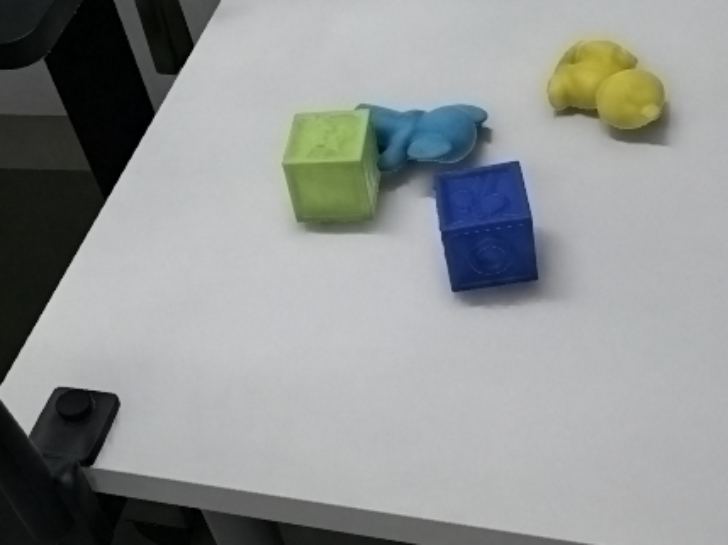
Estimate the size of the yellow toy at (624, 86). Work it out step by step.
Physical span ~ 7.9 cm
Edge pixels: (556, 67), (665, 99)
Apparent span = sqrt((665 - 556)**2 + (99 - 67)**2) = 114 px
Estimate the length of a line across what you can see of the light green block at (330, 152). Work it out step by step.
Physical span ~ 7.6 cm
Edge pixels: (329, 110), (332, 220)
Apparent span = sqrt((332 - 329)**2 + (220 - 110)**2) = 110 px
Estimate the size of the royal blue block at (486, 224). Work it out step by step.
Physical span ~ 7.4 cm
Edge pixels: (477, 168), (496, 286)
Apparent span = sqrt((496 - 477)**2 + (286 - 168)**2) = 120 px
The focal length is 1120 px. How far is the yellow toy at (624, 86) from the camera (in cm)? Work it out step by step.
Depth = focal length * physical span / apparent span = 1120 * 7.9 / 114 = 77.6 cm
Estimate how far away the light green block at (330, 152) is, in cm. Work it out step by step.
Depth = focal length * physical span / apparent span = 1120 * 7.6 / 110 = 77.4 cm
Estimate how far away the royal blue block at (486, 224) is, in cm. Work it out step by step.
Depth = focal length * physical span / apparent span = 1120 * 7.4 / 120 = 69.1 cm
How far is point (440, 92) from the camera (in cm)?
84.7
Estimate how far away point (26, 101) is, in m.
2.306
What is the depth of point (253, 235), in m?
0.778
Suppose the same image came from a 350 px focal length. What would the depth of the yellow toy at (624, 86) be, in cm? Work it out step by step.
Depth = focal length * physical span / apparent span = 350 * 7.9 / 114 = 24.3 cm
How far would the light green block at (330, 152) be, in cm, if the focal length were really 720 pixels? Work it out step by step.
Depth = focal length * physical span / apparent span = 720 * 7.6 / 110 = 49.7 cm
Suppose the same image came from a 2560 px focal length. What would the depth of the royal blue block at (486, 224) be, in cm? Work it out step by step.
Depth = focal length * physical span / apparent span = 2560 * 7.4 / 120 = 157.9 cm
